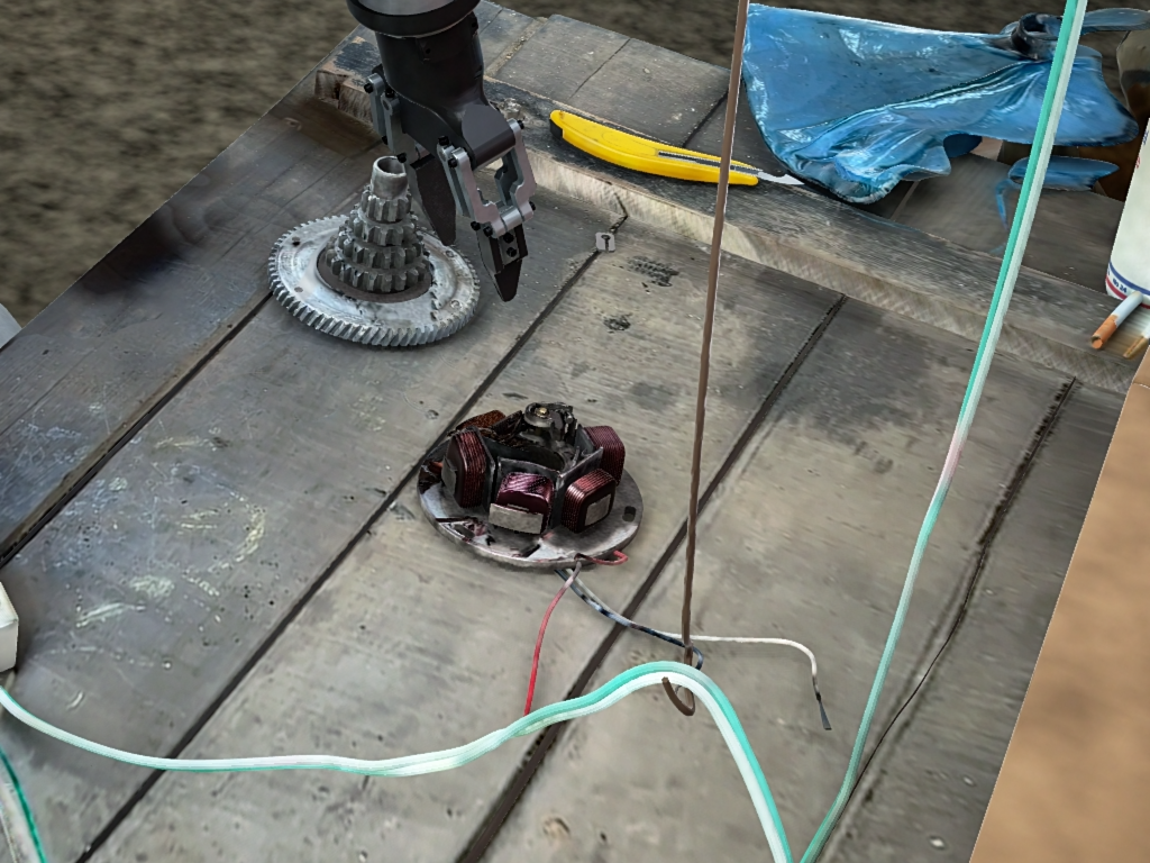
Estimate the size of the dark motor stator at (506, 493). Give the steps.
True span ≈ 11.0 cm
Edges: (422, 510), (626, 471)
Span in the image = sqrt((626 - 422)^2 + (510 - 471)^2) = 208 px
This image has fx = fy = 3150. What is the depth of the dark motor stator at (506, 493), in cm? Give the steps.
Depth = focal length * true span / span in the image = 3150 * 11.0 / 208 = 166.6 cm
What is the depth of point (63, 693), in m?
1.479
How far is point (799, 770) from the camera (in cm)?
151.4
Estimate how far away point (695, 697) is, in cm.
154.8
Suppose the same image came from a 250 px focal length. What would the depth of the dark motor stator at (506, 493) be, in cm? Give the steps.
Depth = focal length * true span / span in the image = 250 * 11.0 / 208 = 13.2 cm
